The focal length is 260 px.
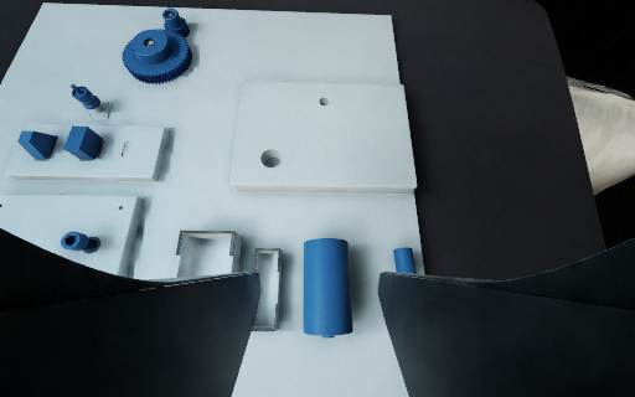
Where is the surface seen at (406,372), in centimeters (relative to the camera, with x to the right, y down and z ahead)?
(2.7, 5.3, 8.0)

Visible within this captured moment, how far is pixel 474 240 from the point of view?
22.0 cm

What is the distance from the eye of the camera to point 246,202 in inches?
8.57

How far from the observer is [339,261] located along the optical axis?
0.174m

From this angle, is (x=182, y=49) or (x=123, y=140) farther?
(x=182, y=49)

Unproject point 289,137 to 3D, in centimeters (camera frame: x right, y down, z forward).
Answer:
(-2.4, -5.2, 22.5)

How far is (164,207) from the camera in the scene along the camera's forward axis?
0.702ft

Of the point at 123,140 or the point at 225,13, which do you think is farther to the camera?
the point at 225,13

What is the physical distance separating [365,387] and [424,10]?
387mm

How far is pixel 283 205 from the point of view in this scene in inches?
8.59

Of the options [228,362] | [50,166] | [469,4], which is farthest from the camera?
[469,4]

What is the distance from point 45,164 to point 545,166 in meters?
0.433

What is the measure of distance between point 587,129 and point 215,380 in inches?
46.42

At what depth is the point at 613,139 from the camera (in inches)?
30.51

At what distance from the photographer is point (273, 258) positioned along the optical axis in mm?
202

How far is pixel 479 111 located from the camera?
0.266m

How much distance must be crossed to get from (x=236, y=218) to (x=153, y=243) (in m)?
0.065
